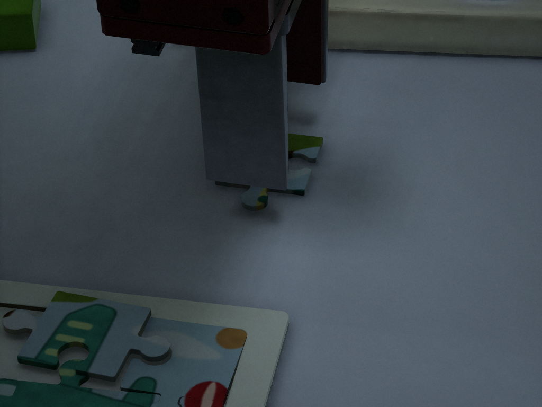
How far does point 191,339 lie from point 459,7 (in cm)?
17.2

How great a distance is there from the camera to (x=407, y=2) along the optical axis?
22.74 inches

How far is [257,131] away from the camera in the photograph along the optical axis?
489mm

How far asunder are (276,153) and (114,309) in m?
0.07

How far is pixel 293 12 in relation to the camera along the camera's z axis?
44.2 centimetres

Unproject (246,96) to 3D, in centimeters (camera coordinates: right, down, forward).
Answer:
(-0.7, -3.0, 48.0)

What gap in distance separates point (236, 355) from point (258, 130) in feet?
0.22

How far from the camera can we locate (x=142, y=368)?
1.500 feet

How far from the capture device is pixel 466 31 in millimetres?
574

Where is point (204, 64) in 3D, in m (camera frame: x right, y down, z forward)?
(-0.019, -0.039, 0.476)

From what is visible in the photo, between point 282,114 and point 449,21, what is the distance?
113 millimetres

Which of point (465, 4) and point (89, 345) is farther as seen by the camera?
point (465, 4)

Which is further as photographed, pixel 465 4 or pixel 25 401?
pixel 465 4

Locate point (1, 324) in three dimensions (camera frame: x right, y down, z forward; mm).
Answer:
(-75, 34, 476)

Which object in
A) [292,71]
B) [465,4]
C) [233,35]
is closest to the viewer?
[233,35]

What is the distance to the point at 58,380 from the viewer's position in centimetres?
45.8

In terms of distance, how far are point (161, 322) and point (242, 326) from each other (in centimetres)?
2.3

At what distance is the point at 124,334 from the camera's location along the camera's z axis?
0.47 metres

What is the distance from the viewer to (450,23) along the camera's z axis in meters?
0.57

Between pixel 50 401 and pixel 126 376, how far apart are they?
2.2 centimetres

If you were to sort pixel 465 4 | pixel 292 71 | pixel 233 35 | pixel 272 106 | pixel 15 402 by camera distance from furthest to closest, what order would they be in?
pixel 465 4 → pixel 292 71 → pixel 272 106 → pixel 15 402 → pixel 233 35

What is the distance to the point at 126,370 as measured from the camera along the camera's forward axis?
46.0 cm

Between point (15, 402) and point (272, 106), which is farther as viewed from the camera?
point (272, 106)
